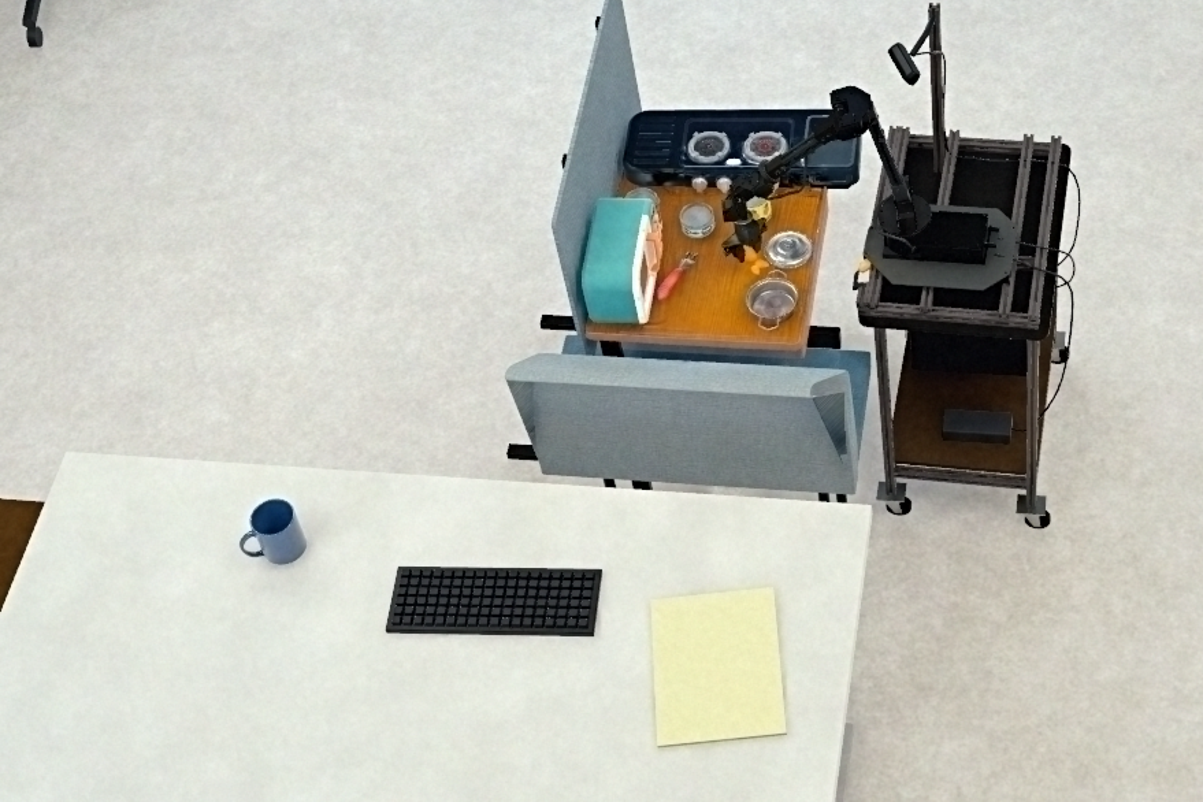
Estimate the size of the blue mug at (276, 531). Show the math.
Real size ≈ 11.4 cm
Opposite edges: (249, 520), (306, 544)
Size in the image = sqrt((306 - 249)^2 + (544 - 520)^2) = 62 px
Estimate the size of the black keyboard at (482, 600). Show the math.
Real size ≈ 35.7 cm
Opposite edges: (391, 600), (598, 602)
Size in the image = sqrt((598 - 391)^2 + (602 - 600)^2) = 207 px
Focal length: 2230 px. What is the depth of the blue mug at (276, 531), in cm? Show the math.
Distance = focal length * real size / size in the image = 2230 * 11.4 / 62 = 410.0 cm
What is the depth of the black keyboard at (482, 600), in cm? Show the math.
Distance = focal length * real size / size in the image = 2230 * 35.7 / 207 = 384.6 cm
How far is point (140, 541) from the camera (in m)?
3.977
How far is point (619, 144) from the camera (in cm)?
446.5
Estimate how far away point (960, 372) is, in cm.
470.5
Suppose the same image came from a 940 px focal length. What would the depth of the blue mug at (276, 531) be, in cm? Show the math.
Distance = focal length * real size / size in the image = 940 * 11.4 / 62 = 172.8 cm
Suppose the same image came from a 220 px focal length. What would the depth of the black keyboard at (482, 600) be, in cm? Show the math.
Distance = focal length * real size / size in the image = 220 * 35.7 / 207 = 37.9 cm
